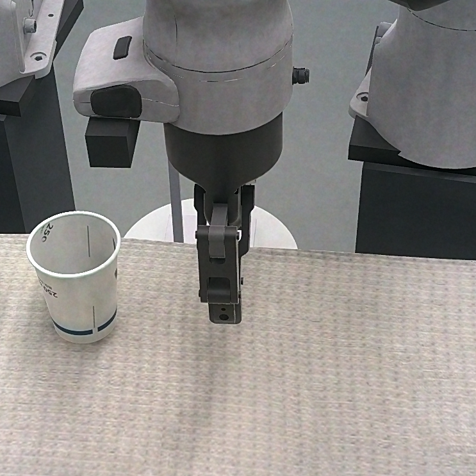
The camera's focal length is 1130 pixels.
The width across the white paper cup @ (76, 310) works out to 6.3 centimeters.
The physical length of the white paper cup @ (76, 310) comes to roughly 10.5 centimeters.
